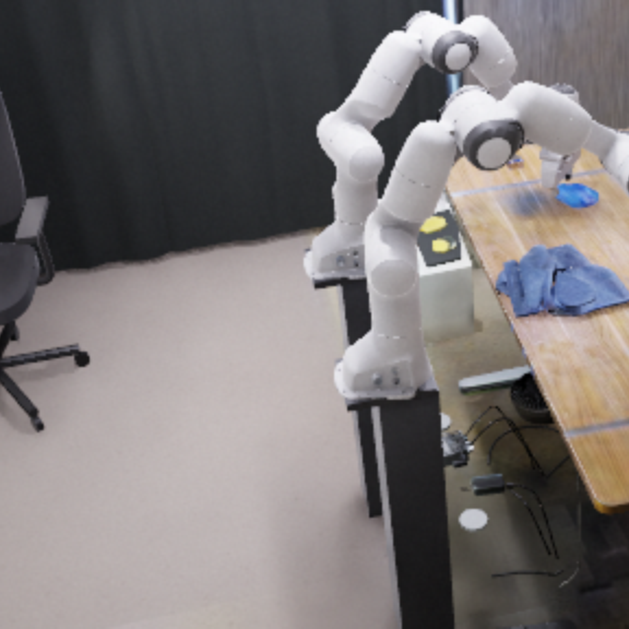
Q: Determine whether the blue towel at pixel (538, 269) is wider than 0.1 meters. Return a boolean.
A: True
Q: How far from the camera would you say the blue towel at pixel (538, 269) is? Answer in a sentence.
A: From the viewpoint of this photo, the blue towel at pixel (538, 269) is 2.85 meters away.
